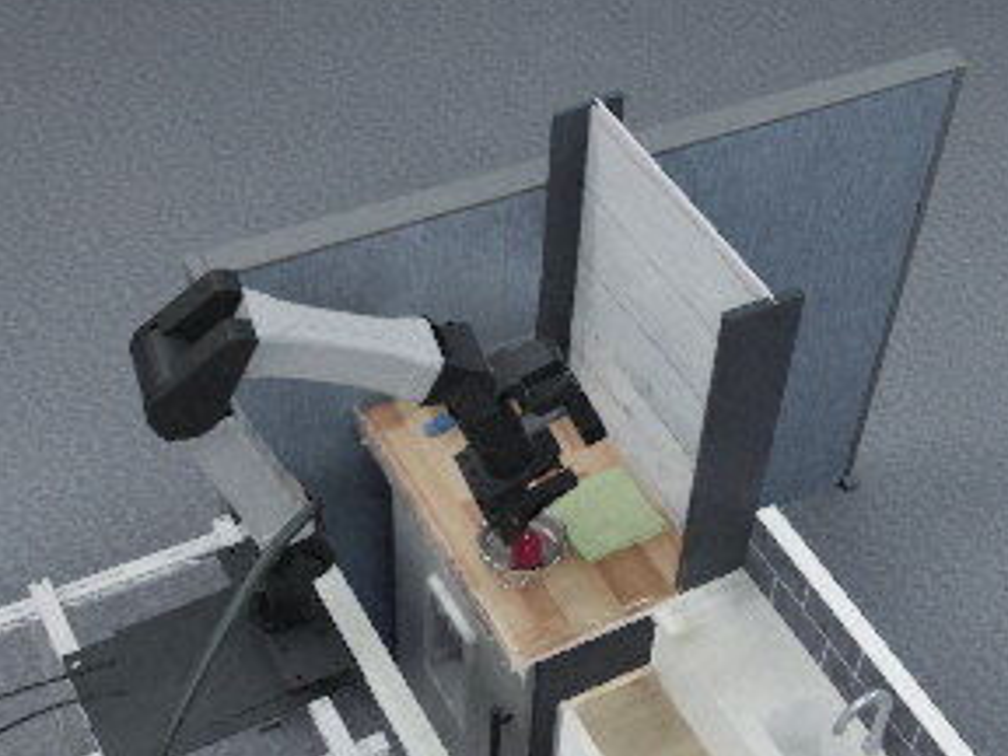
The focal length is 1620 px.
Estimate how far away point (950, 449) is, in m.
2.824
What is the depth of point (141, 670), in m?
1.621
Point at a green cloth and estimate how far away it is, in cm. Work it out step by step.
Location: (617, 519)
Edge pixels: (567, 529), (643, 497)
Apparent span = √((643 − 567)² + (529 − 497)²) = 82 px
True span ≈ 9.8 cm
Distance from the camera = focal length × true span / apparent span = 1620 × 9.8 / 82 = 193.6 cm
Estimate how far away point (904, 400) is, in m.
2.891
